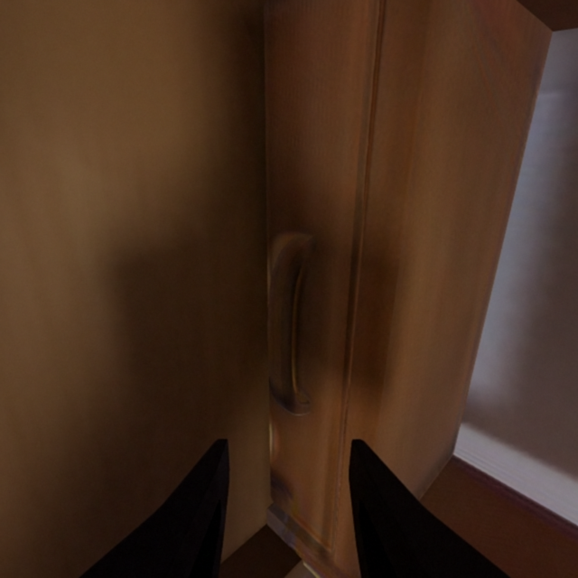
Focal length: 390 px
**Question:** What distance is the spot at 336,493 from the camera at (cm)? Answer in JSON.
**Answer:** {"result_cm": 19.6}

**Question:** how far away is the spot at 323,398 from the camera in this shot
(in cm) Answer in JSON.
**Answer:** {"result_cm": 18.2}

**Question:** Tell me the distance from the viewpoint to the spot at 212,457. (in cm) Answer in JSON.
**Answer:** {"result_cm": 9.3}

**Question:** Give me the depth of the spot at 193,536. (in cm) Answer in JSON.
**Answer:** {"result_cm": 7.0}

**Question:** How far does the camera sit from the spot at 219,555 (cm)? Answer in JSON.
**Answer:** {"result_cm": 9.4}

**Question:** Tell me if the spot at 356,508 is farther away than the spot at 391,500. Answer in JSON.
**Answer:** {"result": true}

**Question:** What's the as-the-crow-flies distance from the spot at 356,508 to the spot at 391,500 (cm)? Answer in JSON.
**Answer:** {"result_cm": 2.8}

